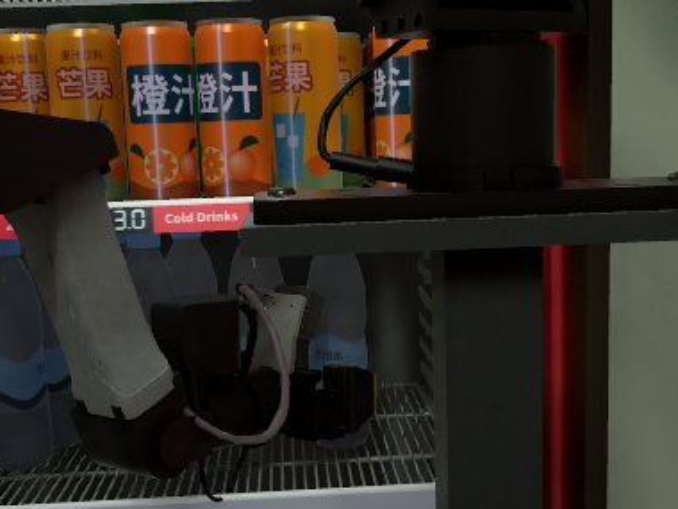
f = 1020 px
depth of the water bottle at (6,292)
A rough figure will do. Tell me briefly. Roughly 91 centimeters from the viewpoint.
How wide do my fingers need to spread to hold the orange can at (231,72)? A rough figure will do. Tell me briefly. Somewhere near 5 centimeters.
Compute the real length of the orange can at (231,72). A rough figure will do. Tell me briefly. Around 13 centimeters, longest side.
